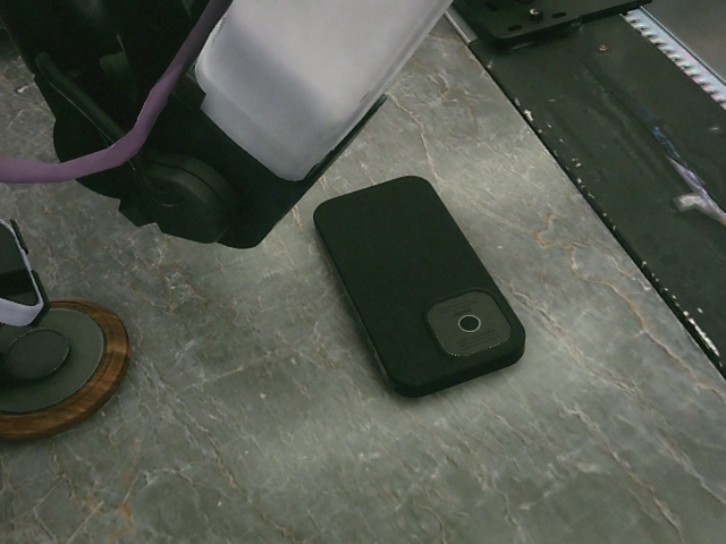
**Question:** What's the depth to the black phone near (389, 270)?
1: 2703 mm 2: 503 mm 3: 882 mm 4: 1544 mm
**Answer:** 2

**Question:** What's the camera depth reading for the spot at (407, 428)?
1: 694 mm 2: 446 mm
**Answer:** 2

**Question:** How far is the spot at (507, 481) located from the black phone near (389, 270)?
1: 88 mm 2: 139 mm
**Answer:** 2

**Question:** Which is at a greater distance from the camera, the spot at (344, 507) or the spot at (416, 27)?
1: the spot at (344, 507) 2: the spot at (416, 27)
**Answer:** 1

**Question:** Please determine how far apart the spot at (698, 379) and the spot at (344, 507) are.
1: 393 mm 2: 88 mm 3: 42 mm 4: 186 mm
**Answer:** 4

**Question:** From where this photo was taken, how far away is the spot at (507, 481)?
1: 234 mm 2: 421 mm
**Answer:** 2

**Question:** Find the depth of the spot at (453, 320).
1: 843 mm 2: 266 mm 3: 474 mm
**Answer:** 3

